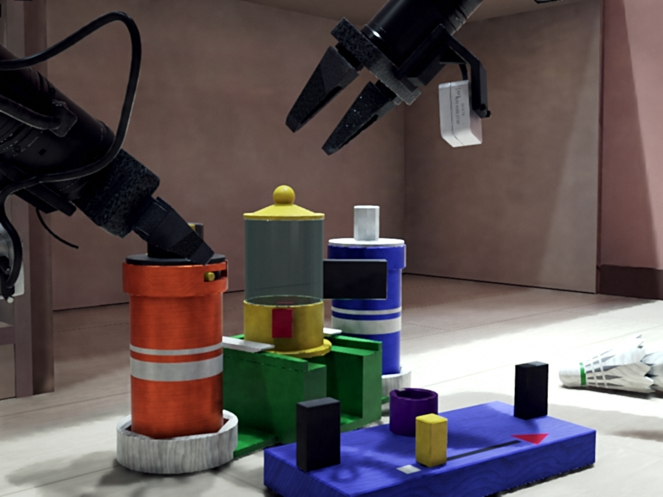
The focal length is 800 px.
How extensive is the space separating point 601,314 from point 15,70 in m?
1.156

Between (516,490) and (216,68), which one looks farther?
(216,68)

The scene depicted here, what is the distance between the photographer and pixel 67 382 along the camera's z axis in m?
0.886

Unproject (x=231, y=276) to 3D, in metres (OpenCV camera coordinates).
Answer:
(-0.209, 0.059, 1.664)

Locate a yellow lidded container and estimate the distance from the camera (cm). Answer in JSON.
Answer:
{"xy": [274, 239], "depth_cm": 69.8}

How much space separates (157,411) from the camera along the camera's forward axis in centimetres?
60.8

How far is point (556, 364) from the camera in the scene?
992mm

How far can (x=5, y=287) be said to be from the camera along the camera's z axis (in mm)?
487

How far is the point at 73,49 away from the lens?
4.585ft

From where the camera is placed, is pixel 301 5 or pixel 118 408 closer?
pixel 118 408

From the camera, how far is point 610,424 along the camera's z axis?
0.738 meters

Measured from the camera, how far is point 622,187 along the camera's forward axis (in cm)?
162.5

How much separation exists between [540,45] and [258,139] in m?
0.636

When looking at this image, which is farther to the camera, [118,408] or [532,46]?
[532,46]

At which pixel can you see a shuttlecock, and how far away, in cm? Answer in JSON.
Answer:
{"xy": [629, 373], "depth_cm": 83.5}

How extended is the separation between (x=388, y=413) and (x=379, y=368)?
0.195 ft

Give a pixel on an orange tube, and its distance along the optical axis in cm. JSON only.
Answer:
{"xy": [158, 309], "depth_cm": 60.2}

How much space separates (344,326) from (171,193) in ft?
2.720

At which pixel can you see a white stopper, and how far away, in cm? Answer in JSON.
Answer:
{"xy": [369, 220], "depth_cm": 82.1}

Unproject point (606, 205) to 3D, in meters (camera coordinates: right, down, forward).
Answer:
(0.569, -0.089, 1.652)

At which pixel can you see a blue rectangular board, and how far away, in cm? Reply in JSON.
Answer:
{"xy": [407, 459], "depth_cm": 55.5}

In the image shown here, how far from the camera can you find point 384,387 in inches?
31.52
